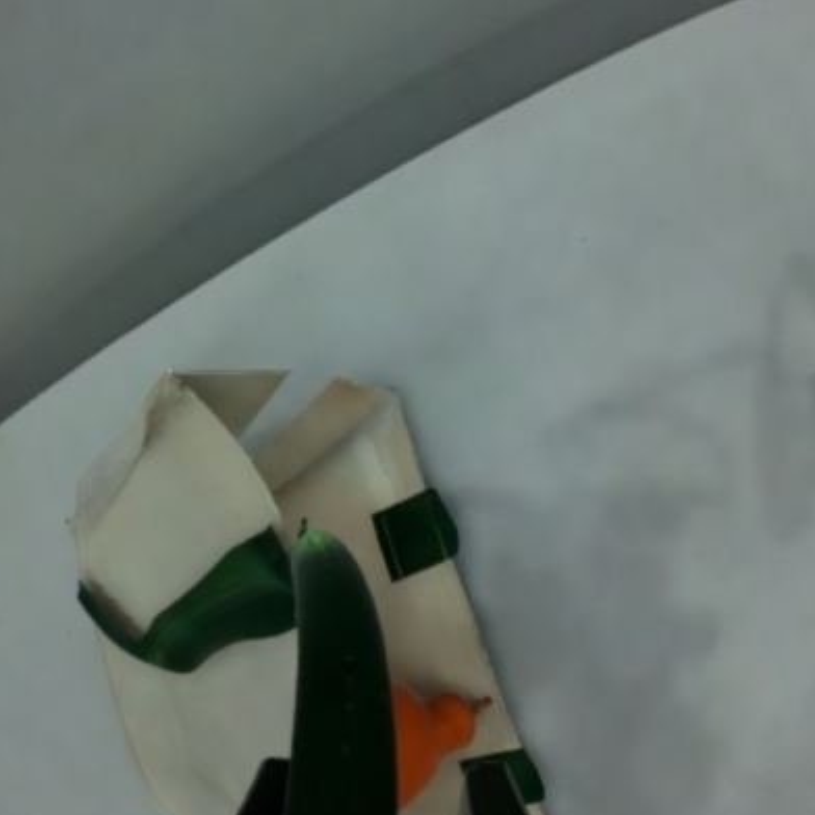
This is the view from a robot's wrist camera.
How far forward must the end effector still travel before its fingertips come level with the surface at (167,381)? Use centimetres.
15
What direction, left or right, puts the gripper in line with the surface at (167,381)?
left
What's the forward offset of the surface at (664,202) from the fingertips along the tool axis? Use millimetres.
283
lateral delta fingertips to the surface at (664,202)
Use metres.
right: 0.16
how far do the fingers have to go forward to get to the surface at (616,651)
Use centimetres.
17
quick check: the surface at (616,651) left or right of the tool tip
right
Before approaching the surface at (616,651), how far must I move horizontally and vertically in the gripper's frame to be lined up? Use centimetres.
right: 12 / down: 13
